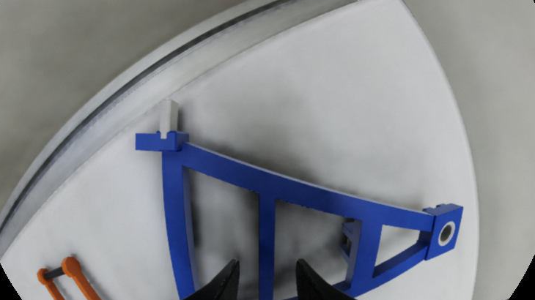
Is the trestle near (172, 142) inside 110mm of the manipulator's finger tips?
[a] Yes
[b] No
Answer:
a
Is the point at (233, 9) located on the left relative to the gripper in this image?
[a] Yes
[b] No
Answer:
a
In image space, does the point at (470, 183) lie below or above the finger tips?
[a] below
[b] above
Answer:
b
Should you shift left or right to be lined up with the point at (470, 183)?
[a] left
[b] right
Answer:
b
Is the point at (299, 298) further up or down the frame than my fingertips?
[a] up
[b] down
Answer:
b
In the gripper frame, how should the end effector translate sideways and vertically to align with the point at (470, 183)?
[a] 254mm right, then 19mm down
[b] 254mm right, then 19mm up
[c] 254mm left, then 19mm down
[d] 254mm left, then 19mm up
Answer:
a
